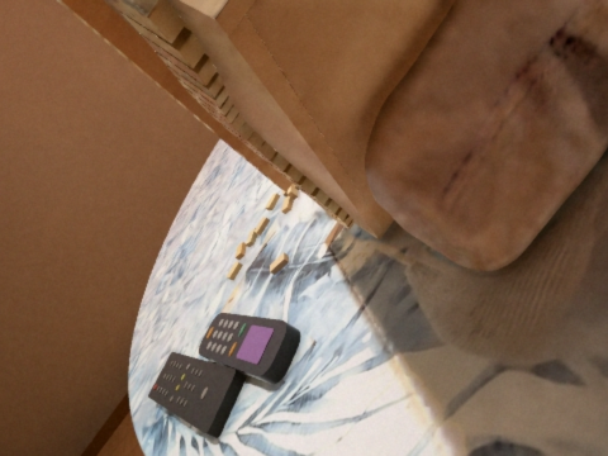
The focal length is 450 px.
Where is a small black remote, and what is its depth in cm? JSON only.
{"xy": [269, 347], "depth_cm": 31.2}
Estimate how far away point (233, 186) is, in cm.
70.5
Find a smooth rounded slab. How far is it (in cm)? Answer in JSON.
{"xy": [513, 75], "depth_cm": 17.2}
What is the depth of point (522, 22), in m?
0.17
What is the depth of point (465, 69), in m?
0.17
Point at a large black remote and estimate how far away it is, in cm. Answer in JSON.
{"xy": [205, 399], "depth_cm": 34.9}
